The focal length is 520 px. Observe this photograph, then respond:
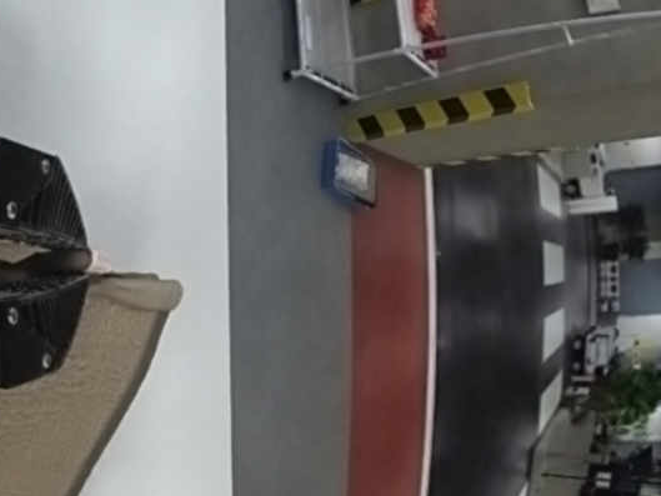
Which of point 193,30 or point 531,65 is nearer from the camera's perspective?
point 193,30

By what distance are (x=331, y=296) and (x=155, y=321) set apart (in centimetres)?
178.6

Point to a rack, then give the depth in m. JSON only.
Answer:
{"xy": [326, 30], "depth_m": 1.976}

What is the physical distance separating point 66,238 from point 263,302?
1540 mm

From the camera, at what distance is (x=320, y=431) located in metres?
1.936

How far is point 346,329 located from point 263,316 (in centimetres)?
53.0

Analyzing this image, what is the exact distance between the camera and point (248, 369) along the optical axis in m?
1.608

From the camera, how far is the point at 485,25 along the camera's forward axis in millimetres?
1840

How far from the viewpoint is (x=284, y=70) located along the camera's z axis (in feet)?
6.078

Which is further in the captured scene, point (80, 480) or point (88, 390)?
point (80, 480)

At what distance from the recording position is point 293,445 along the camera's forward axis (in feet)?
5.872

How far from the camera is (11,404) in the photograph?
0.648 feet

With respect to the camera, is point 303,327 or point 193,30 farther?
point 303,327

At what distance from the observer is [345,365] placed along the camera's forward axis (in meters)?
2.095

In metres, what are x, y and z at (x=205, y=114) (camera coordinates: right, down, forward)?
(-0.107, -0.117, 0.430)

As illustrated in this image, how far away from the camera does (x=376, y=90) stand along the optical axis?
80.44 inches

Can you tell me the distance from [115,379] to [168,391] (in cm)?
14.7

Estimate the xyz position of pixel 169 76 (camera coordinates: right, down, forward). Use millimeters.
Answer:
(-131, -143, 397)
